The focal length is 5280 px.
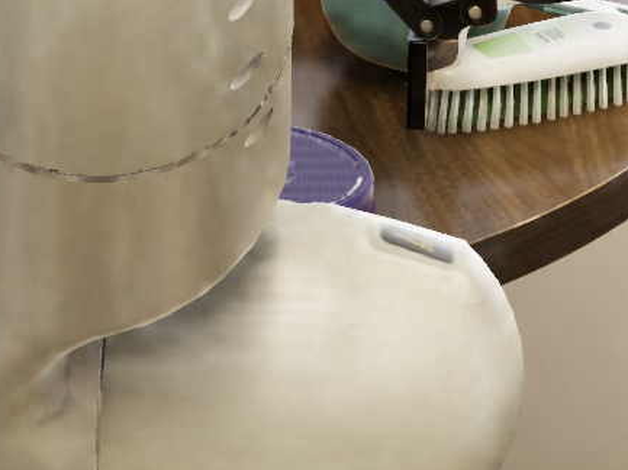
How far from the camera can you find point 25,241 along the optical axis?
4.949 feet

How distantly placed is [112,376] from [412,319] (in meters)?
0.094

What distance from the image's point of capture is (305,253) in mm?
1628

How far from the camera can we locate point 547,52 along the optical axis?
2151 millimetres

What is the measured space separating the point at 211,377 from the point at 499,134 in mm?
552

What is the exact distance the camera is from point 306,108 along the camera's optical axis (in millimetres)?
2163

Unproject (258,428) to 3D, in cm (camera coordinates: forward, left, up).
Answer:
(161.4, 1.7, -5.9)

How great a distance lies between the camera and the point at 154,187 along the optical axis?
1.481m

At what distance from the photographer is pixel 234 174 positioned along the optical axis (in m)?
1.500

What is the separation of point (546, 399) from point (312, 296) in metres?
1.632

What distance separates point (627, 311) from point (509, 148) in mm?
1089

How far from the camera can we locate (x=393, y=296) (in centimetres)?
162.3

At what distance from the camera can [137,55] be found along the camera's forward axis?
56.34 inches

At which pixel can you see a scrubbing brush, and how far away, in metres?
(486,67), 2.137 metres

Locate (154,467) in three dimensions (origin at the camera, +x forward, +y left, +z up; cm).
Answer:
(162.2, 4.9, -7.1)
